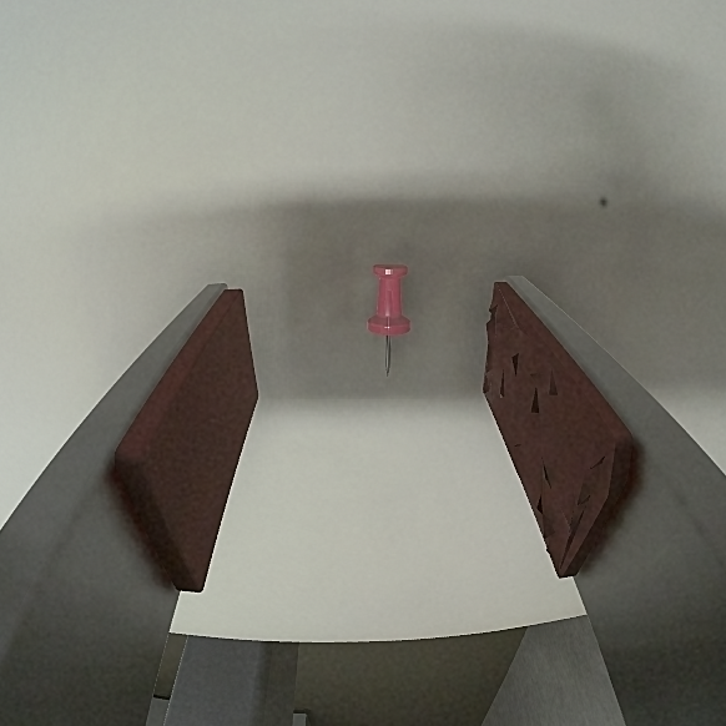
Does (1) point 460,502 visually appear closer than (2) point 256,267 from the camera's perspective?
No

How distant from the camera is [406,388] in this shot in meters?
0.102

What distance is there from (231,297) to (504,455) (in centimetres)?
7.8

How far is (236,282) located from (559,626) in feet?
5.300

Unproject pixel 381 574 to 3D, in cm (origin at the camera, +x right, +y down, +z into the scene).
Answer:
(0.5, 6.3, 12.6)

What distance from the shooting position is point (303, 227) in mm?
88

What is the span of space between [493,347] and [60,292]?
3.76 inches

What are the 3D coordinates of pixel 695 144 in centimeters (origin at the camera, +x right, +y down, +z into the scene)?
(7.8, -5.2, 7.9)

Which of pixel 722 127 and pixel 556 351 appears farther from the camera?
pixel 722 127

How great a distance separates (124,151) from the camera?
3.15 inches

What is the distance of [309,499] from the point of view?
11.4 cm

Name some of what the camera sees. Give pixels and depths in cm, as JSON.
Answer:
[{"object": "pink push pin", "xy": [392, 313], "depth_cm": 9.0}]

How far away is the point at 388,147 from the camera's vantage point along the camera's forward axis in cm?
8.2

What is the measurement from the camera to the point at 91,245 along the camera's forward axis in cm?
8.7

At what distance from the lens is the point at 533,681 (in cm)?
138.6

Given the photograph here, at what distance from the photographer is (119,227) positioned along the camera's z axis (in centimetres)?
8.6

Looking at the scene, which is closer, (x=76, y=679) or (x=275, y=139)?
(x=76, y=679)

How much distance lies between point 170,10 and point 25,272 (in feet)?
0.225
